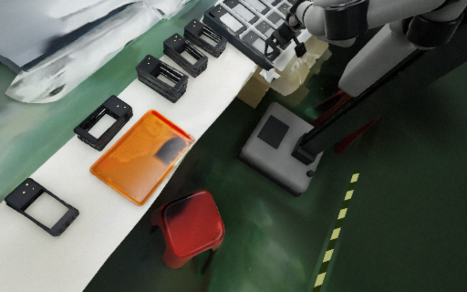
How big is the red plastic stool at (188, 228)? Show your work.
Actual size ~ 25.2 cm
Opposite edges: (164, 238), (220, 216)
Size in the image = sqrt((220 - 164)**2 + (238 - 216)**2) = 60 px
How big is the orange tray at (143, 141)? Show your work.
Actual size ~ 27.8 cm
Opposite edges: (114, 189), (170, 121)
Size in the image = sqrt((170 - 114)**2 + (189 - 121)**2) = 88 px
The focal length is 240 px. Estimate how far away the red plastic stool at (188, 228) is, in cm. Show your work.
Distance from the camera = focal length * actual size / size in the image = 240 * 25.2 / 60 = 100.8 cm
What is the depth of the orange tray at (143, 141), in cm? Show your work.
Distance from the camera = focal length * actual size / size in the image = 240 * 27.8 / 88 = 75.8 cm
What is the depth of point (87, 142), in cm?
72.6
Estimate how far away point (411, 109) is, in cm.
225.2
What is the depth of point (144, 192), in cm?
73.0
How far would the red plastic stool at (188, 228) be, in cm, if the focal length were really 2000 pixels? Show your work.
Distance from the camera = focal length * actual size / size in the image = 2000 * 25.2 / 60 = 840.0 cm
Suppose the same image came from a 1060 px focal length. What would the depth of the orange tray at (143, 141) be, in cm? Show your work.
Distance from the camera = focal length * actual size / size in the image = 1060 * 27.8 / 88 = 334.9 cm
